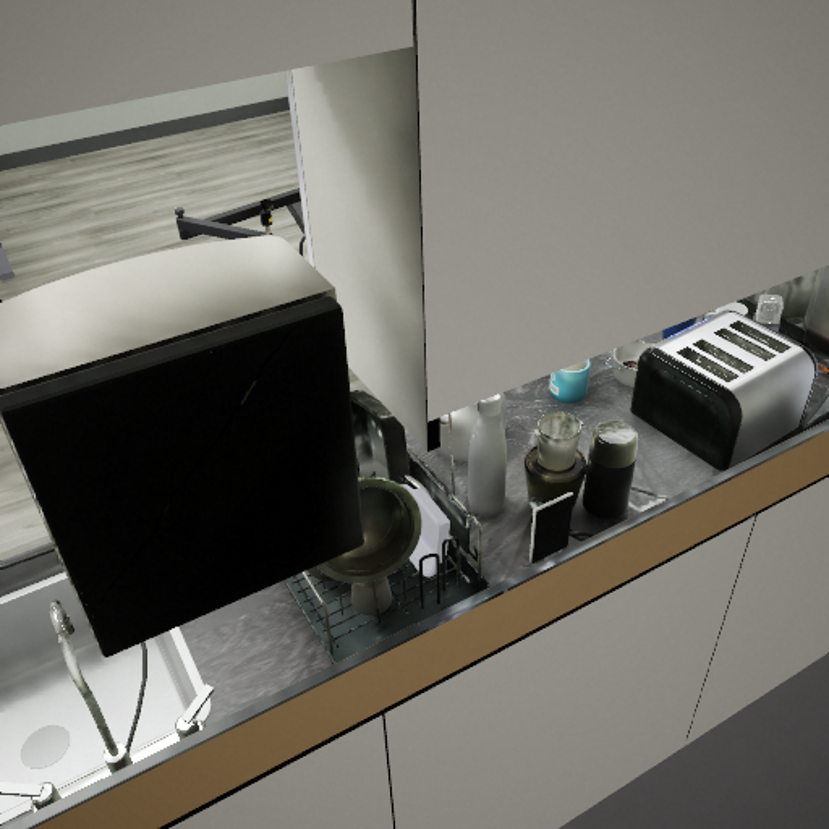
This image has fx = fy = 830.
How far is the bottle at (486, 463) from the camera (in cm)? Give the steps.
Real size ≈ 6.9 cm
Endpoints: (468, 463), (506, 463)
Size in pixels = 506 - 468 = 38 px
Depth = focal length × real size / size in pixels = 830 × 6.9 / 38 = 150.7 cm
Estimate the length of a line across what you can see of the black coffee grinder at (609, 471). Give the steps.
Real size ≈ 18.8 cm
Endpoints: (603, 517), (616, 421)
Size in pixels = √((616 - 603)² + (517 - 421)²) = 97 px
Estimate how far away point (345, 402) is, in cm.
92.8
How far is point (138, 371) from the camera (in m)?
0.777
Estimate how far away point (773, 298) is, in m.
1.864
